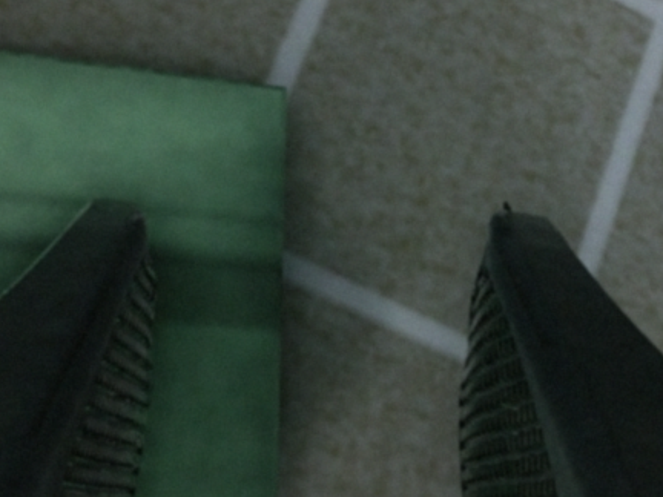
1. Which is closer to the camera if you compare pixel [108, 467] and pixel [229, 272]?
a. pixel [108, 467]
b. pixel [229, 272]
a
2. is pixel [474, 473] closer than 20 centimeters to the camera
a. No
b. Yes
b
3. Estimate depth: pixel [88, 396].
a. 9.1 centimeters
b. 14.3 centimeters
a
